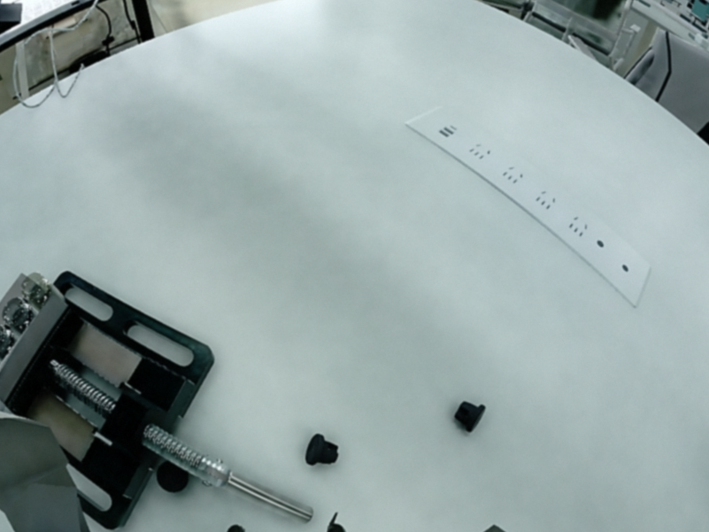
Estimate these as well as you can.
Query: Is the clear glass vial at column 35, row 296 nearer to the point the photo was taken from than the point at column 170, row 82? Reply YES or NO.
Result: YES.
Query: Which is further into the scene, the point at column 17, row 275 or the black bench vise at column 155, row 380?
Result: point at column 17, row 275
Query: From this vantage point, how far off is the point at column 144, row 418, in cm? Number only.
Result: 16.5
